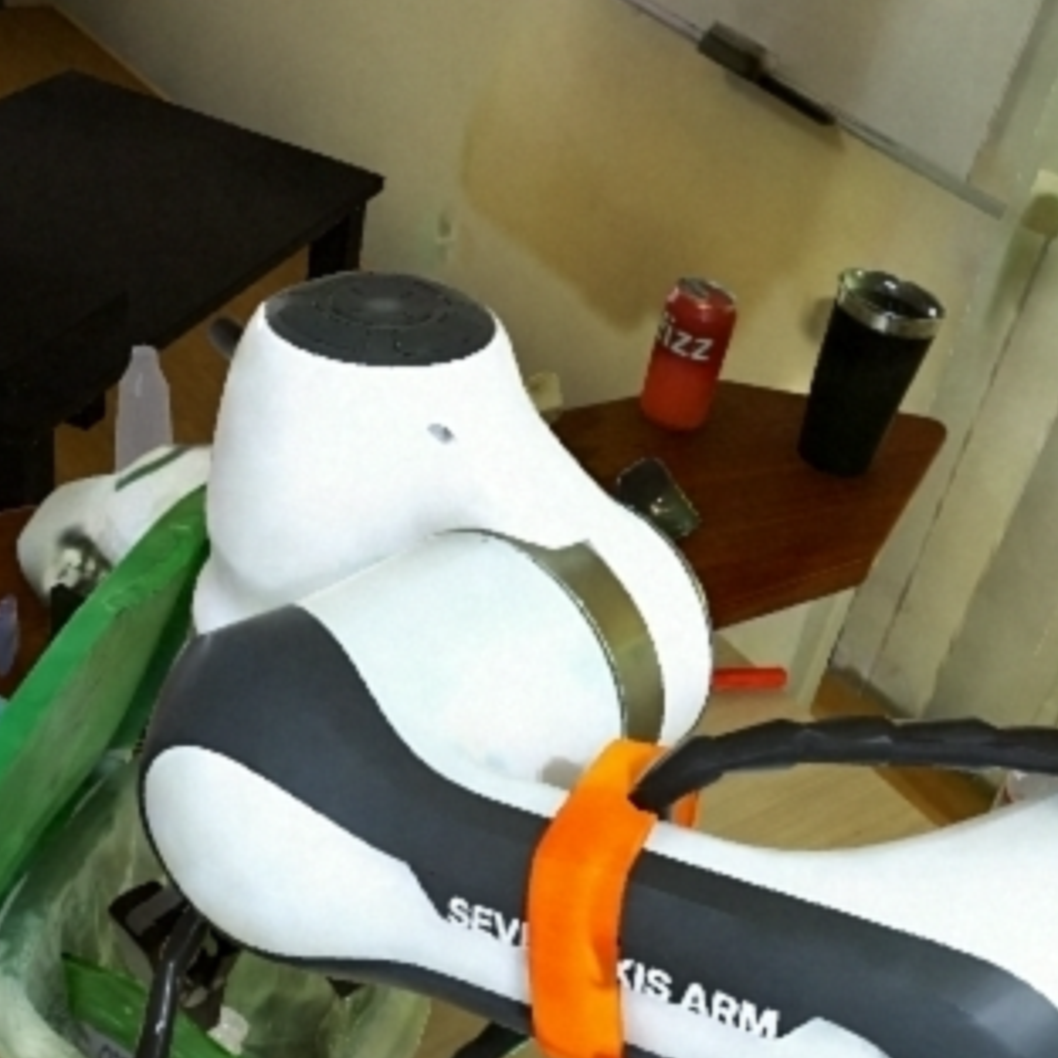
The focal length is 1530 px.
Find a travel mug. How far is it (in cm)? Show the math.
Pixel: (883, 327)
Endpoints: (807, 463), (902, 278)
Apparent span = √((902 - 807)² + (463 - 278)²) = 208 px
Actual span ≈ 19.1 cm
Distance = focal length · actual span / apparent span = 1530 · 19.1 / 208 = 140.5 cm
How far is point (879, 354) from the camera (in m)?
1.365
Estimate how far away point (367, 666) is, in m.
0.388
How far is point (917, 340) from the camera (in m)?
1.358
